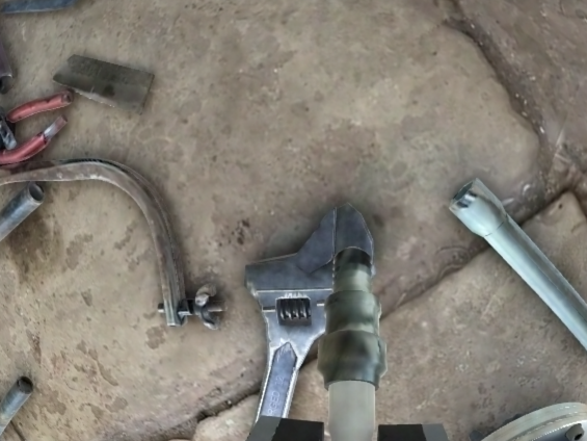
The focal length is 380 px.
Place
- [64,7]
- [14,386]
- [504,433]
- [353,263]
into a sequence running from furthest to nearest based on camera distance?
[14,386] > [64,7] > [504,433] > [353,263]

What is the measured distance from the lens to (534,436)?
175 mm

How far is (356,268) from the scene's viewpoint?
3.99 inches

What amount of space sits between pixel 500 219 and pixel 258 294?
15.9cm

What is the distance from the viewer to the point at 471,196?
8.17 inches

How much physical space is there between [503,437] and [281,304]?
0.170m

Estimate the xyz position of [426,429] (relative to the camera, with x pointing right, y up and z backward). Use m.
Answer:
(0.027, -0.045, -0.070)

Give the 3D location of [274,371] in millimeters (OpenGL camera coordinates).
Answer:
(-15, -104, -250)

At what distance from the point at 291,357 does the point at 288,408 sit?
42mm

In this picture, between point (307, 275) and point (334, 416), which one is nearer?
point (334, 416)

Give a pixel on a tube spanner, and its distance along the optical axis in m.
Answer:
(476, 203), 0.207 m

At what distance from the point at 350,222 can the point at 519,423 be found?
17.3 cm

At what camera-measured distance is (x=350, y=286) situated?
97 mm

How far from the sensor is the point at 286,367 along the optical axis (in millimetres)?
248

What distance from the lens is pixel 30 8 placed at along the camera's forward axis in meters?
0.280

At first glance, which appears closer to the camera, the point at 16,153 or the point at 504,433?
the point at 504,433

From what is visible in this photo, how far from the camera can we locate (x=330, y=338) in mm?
86

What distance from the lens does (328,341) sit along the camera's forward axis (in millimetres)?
86

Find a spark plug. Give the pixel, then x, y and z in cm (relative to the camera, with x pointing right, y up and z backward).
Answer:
(359, 349), at (1.4, -2.9, -8.2)
